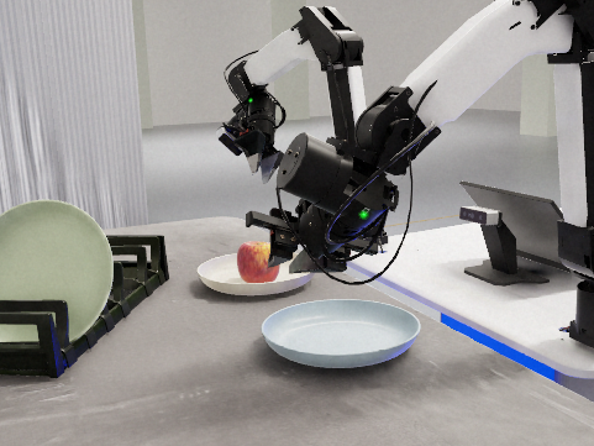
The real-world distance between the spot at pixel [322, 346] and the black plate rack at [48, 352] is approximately three hundred twenty-one millimetres.
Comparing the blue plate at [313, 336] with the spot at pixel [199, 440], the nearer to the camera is the spot at pixel [199, 440].
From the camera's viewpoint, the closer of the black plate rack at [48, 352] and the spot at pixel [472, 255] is the black plate rack at [48, 352].
